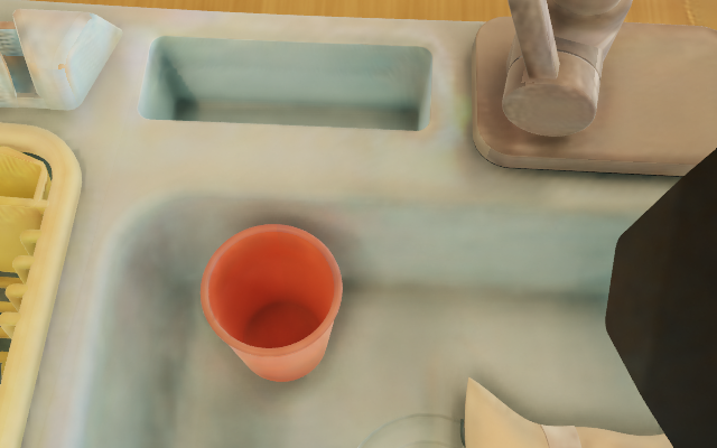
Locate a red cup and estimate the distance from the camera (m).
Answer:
(266,291), 0.281 m

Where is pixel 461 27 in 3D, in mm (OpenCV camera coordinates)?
(35, -68, 275)

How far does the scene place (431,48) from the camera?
27.1 centimetres

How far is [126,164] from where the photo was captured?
249 millimetres

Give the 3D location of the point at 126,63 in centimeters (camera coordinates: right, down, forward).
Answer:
(-7.7, -5.3, 26.6)

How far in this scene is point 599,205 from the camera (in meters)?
0.247

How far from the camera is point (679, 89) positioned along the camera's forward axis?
0.257m

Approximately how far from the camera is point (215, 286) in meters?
0.246

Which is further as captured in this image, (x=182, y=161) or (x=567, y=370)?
(x=567, y=370)

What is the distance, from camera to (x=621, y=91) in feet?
0.839

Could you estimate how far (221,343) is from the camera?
28.5 cm

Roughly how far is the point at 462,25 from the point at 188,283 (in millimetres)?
133

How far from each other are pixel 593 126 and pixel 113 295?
0.156m

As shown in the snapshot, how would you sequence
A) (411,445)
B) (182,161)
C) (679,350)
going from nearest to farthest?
(679,350) < (182,161) < (411,445)

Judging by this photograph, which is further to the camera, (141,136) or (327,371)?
(327,371)

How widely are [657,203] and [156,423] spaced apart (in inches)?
8.81

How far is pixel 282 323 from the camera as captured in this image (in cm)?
28.7
